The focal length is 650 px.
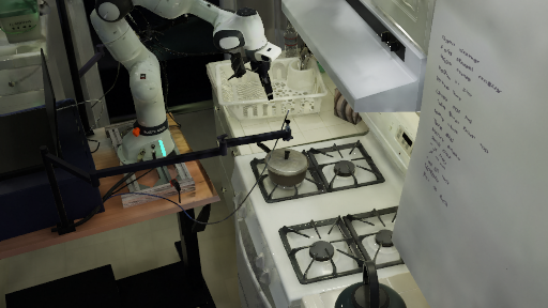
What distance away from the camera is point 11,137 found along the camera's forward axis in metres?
2.359

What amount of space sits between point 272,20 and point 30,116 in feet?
6.890

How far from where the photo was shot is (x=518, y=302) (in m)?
1.288

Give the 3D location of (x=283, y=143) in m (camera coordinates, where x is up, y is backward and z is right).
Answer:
(0.041, -2.608, 0.036)

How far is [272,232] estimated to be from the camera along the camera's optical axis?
2202mm

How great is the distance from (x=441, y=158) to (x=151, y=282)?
1.947 m

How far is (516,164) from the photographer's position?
4.044 feet

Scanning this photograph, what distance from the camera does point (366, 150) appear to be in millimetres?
2583

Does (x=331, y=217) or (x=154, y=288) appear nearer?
(x=331, y=217)

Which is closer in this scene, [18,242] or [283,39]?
[18,242]

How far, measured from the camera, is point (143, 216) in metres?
2.353

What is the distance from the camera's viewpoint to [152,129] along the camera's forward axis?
2474mm

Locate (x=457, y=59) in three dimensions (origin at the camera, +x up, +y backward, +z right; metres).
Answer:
(0.200, -1.380, 0.388)

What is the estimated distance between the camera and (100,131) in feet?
9.122

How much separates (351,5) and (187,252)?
4.726 feet

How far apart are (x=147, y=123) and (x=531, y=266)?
1.594 meters

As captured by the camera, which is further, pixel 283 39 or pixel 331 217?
pixel 283 39
